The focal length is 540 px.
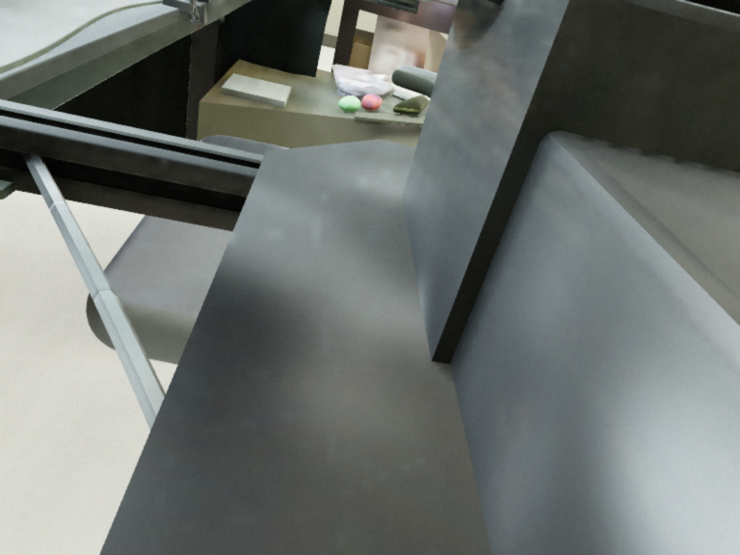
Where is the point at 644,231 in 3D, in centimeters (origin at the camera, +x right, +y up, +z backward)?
(2.4, 0.4, -4.8)

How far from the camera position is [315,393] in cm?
8.0

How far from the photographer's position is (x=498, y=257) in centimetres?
8.0

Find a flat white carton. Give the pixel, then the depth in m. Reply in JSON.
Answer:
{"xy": [266, 96], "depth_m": 0.936}

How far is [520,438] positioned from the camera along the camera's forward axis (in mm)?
63

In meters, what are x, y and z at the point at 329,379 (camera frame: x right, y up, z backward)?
(-0.006, -0.016, -0.083)

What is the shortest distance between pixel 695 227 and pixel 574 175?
0.050ft

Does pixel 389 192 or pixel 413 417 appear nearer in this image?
pixel 413 417

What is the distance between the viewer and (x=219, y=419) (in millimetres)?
72

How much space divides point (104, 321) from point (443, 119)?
8.1 centimetres

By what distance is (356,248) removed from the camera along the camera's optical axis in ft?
0.39

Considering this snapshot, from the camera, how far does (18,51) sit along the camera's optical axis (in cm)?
26.0

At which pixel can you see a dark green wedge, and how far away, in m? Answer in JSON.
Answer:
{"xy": [409, 102], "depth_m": 1.075}

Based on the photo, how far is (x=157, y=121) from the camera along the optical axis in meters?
1.25

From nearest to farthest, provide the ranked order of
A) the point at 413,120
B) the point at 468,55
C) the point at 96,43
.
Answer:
the point at 468,55 → the point at 96,43 → the point at 413,120

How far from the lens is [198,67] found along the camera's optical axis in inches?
42.01

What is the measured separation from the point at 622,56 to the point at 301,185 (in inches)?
3.53

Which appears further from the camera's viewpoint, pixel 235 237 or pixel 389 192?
pixel 389 192
